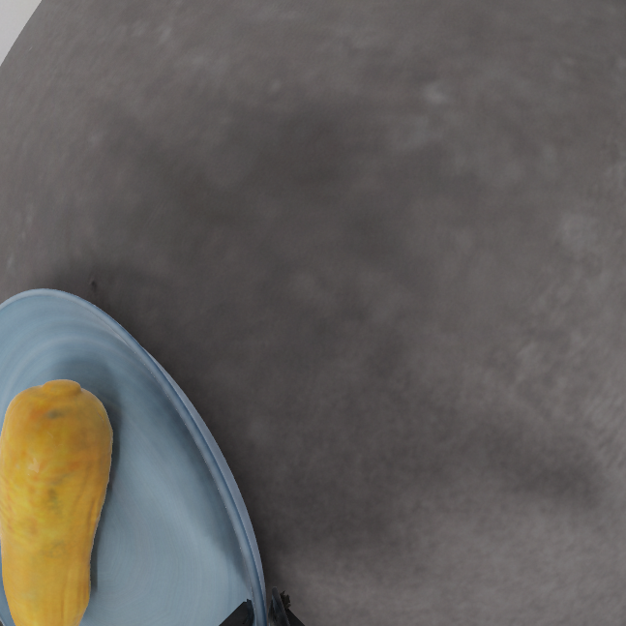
Operator: The gripper must shift which way to line up with the yellow vegetable, left or right?
Robot: left
Operator: How far must the jaws travel forward to reach the level of the yellow vegetable? (Unit: centimeters) Number only.
Robot: 1.5
